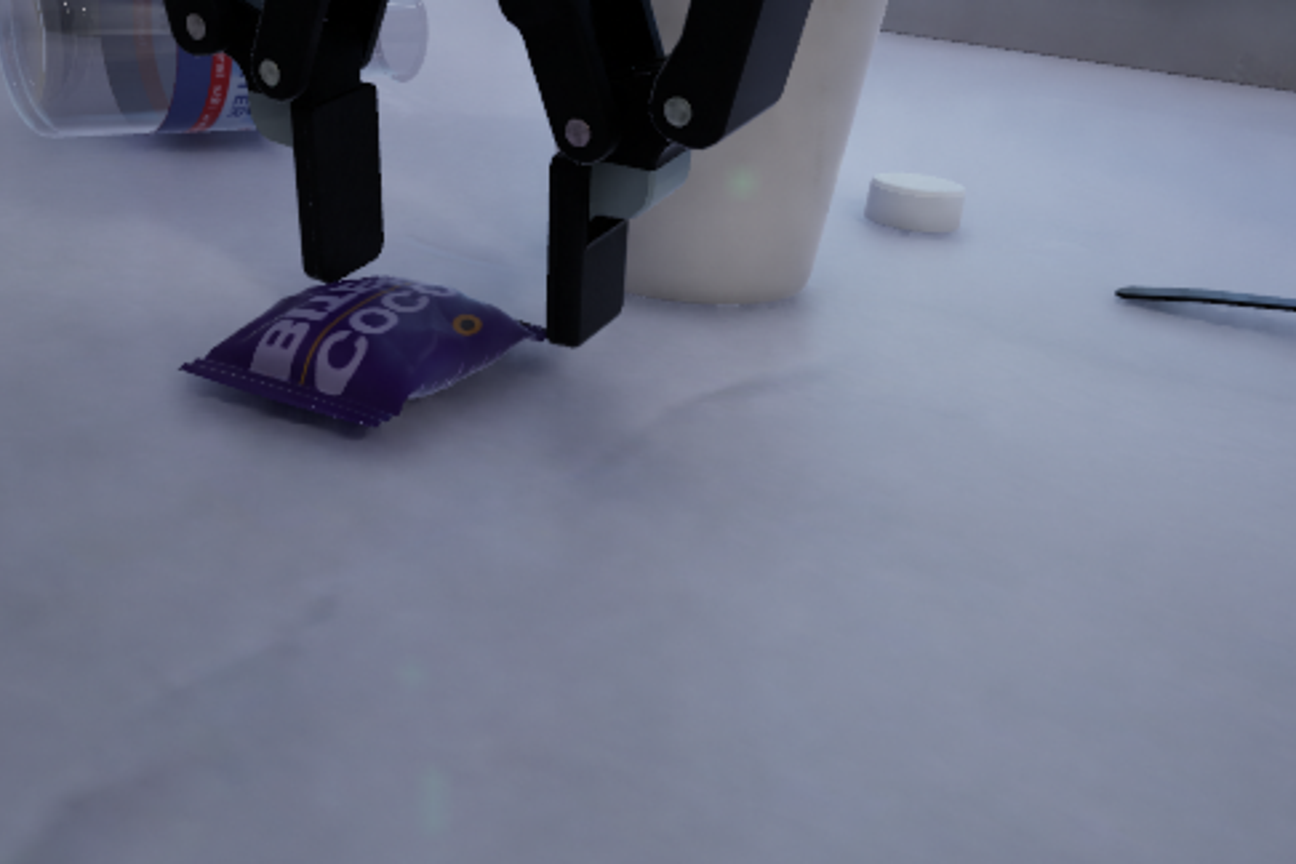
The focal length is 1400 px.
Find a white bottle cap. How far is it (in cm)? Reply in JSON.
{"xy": [892, 209], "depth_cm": 42.7}
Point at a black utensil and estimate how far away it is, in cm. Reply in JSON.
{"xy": [1158, 294], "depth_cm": 36.6}
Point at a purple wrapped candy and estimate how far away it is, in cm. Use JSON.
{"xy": [385, 350], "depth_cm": 25.2}
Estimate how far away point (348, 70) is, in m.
0.282
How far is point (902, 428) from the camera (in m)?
0.274
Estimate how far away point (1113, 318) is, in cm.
35.7
